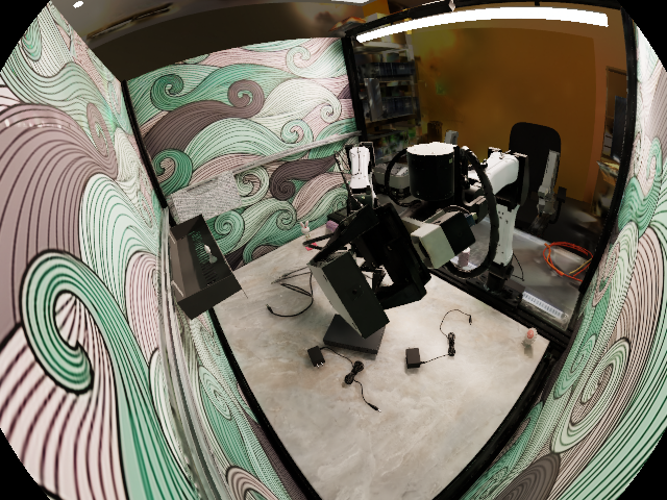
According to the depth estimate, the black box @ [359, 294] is 0.199 metres from the camera.
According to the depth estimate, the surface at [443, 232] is 0.196 metres from the camera.
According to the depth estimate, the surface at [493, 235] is 0.221 metres from the camera.
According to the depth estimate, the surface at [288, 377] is 0.643 metres from the camera.
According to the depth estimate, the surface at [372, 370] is 0.624 metres from the camera.
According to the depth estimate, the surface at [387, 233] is 0.298 metres from the camera.
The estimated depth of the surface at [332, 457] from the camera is 0.445 metres.
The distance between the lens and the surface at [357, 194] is 0.701 metres.
